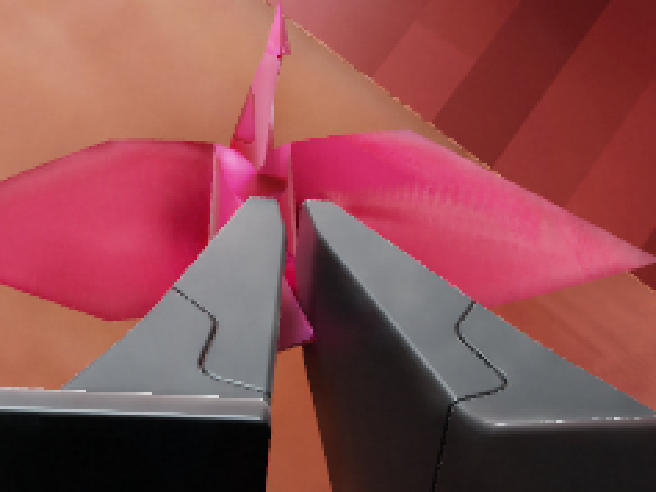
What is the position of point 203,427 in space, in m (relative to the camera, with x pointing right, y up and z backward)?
(-0.006, -0.007, -0.032)

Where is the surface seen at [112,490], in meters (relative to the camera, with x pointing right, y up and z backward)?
(-0.010, -0.010, -0.033)

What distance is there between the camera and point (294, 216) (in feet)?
0.462

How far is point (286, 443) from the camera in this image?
191 millimetres

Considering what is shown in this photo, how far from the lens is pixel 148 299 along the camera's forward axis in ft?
0.446

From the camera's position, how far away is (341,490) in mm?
87

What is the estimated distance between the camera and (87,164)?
0.135 m

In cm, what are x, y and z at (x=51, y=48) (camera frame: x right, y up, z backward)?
(-8.1, 5.7, -19.7)

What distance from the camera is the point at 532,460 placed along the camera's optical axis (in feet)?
0.162

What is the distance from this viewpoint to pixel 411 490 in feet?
0.223

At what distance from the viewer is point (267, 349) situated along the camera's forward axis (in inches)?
2.48

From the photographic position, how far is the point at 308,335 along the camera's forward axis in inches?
3.38
